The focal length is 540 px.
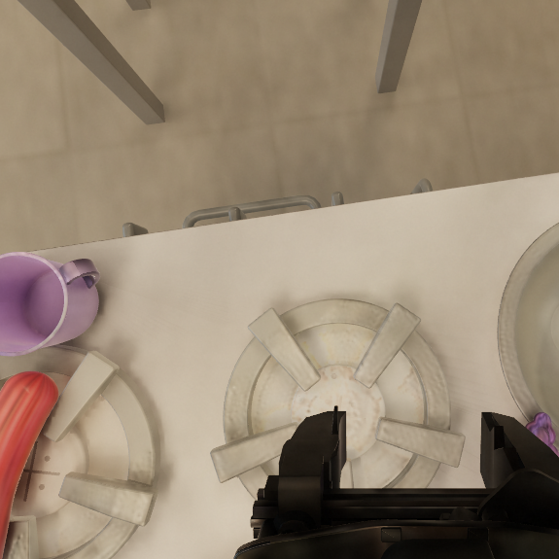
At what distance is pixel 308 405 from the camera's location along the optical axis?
31.6cm

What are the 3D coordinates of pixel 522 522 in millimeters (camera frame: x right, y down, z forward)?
(69, 69, 150)

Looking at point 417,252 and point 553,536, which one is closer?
point 553,536

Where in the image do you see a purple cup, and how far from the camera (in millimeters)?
[14,308], 336 millimeters

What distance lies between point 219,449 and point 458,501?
0.173m

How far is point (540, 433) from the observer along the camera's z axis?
0.290m

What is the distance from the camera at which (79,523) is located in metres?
0.336

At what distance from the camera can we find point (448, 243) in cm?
32.3

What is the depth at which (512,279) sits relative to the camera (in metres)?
0.317

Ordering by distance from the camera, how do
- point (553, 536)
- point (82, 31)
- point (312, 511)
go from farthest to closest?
point (82, 31) > point (312, 511) > point (553, 536)

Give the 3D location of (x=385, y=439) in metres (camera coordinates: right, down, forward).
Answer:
(0.059, 0.087, 0.299)

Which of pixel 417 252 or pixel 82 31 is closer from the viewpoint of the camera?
pixel 417 252

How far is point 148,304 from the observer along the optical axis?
34.0cm

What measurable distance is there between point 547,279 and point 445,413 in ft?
0.427

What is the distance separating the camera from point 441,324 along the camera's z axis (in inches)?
12.66

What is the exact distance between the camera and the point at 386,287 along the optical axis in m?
0.326
